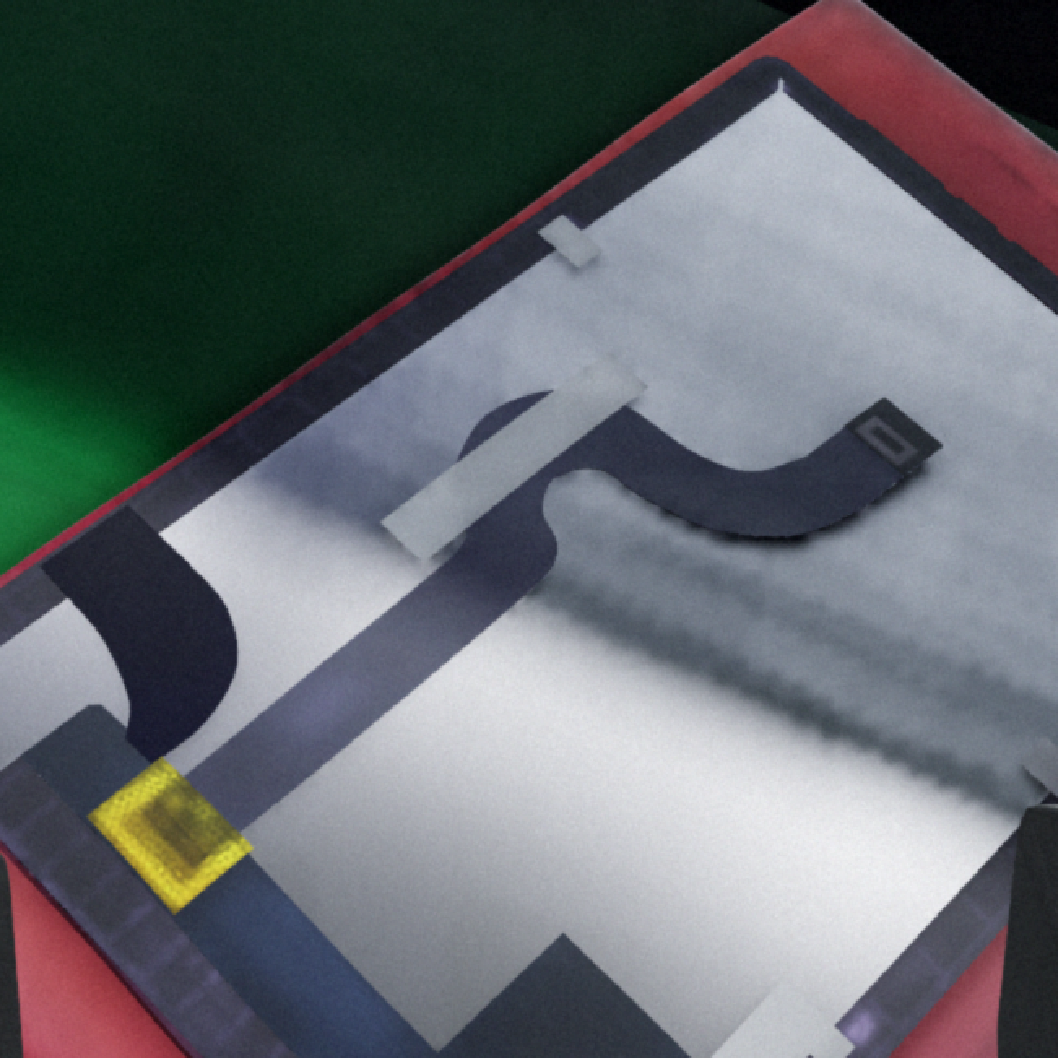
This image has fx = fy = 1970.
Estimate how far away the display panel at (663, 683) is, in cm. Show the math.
Physical size ≈ 15.3 cm
Endpoints: (355, 339), (943, 996)
Size in pixels = √((943 - 355)² + (996 - 339)²) = 882 px
Depth = focal length · physical size / size in pixels = 1970 · 15.3 / 882 = 34.2 cm
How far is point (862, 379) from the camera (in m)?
0.374
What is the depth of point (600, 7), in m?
0.430
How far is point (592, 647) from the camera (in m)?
0.336
